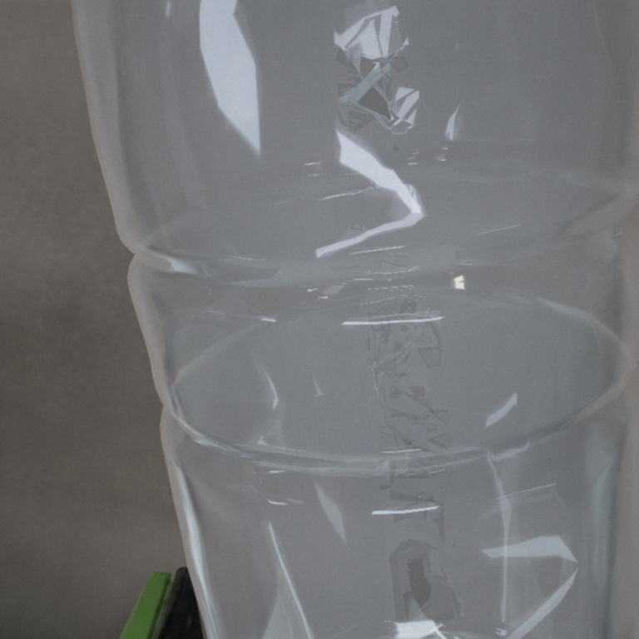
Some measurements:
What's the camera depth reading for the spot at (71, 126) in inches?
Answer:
6.1
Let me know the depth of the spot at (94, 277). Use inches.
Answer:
6.5
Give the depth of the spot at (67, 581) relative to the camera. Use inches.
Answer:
7.7
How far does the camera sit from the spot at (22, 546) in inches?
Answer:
7.6
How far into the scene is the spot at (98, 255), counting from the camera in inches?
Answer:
6.5
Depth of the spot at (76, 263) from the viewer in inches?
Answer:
6.5
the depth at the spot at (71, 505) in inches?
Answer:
7.4
